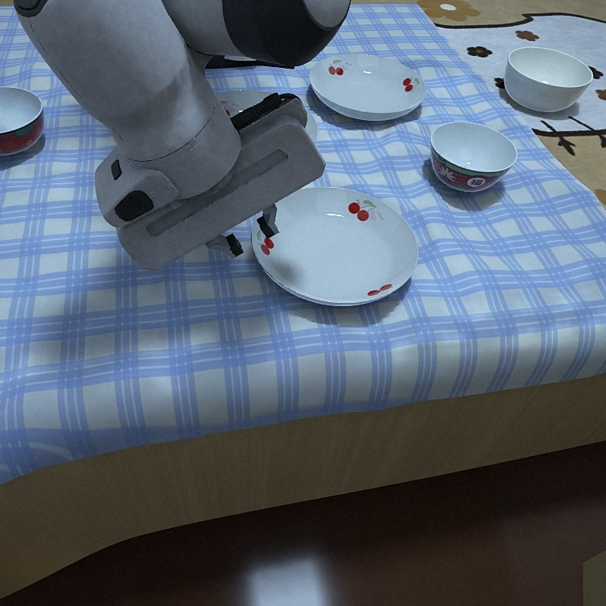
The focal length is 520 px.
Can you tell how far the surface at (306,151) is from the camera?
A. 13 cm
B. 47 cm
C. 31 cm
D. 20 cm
B.
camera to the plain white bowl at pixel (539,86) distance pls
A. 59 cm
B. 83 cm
B.
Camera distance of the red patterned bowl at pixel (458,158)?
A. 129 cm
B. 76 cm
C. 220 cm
B.
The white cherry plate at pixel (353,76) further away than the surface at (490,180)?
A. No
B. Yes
B.
